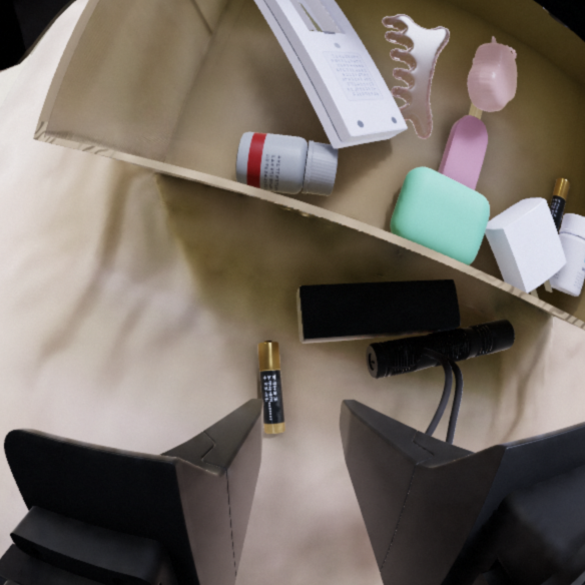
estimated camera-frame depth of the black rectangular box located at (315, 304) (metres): 0.150
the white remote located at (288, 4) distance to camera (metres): 0.122
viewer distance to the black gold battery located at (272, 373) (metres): 0.148
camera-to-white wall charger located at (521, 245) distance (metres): 0.146
